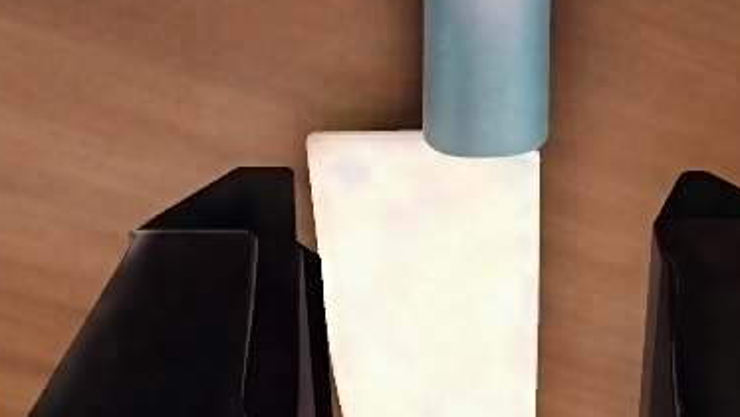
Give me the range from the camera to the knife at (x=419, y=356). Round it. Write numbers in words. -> Twenty-one centimetres.
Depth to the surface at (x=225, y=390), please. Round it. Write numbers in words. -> Ten centimetres.
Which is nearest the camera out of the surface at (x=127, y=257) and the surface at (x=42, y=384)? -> The surface at (x=127, y=257).
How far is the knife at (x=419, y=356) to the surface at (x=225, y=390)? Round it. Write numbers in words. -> Eleven centimetres.
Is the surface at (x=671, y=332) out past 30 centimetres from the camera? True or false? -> False.
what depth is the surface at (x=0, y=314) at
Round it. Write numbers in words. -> Twenty-one centimetres.
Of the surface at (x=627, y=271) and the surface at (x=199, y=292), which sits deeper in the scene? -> The surface at (x=627, y=271).
